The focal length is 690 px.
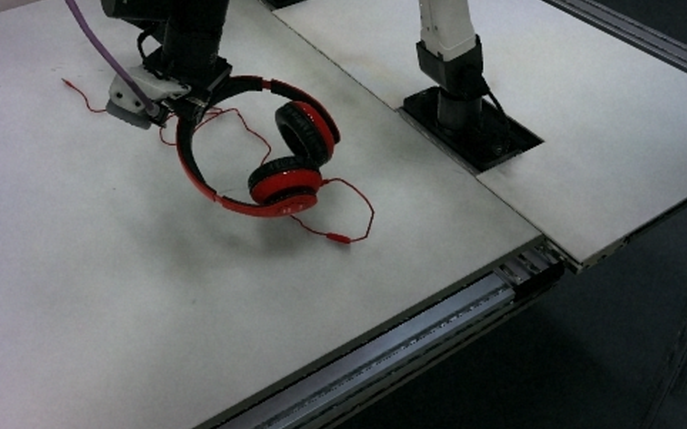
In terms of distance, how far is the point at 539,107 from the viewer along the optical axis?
3.505ft

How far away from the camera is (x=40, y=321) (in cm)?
83.5

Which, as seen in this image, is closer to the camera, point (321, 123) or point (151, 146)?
point (321, 123)

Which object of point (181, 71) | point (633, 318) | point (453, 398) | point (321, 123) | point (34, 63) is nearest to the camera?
point (181, 71)

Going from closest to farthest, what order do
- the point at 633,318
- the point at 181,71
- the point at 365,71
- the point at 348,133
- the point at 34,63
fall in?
1. the point at 181,71
2. the point at 348,133
3. the point at 365,71
4. the point at 34,63
5. the point at 633,318

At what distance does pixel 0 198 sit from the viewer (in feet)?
3.31

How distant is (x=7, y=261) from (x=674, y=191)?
881 millimetres

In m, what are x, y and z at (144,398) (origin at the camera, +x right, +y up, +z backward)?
(-0.213, -0.197, -0.746)

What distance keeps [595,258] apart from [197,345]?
1.633 ft

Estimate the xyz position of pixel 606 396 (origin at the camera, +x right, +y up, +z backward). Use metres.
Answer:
(0.598, -0.415, -1.549)

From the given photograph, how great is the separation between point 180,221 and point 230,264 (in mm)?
114

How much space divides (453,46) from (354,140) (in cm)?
22.7

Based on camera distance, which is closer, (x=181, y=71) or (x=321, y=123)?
(x=181, y=71)

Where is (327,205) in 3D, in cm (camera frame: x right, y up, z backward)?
(-2.2, 1.2, -95.1)

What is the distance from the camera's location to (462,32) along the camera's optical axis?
2.937ft

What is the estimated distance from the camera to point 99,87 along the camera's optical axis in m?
1.21

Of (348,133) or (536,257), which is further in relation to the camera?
(348,133)

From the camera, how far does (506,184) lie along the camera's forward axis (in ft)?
3.09

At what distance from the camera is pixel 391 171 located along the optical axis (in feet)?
3.26

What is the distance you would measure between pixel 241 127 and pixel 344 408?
505mm

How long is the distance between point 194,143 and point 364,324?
1.455ft

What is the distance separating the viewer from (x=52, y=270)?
0.90 metres

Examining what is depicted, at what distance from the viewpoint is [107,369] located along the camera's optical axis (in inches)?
30.59
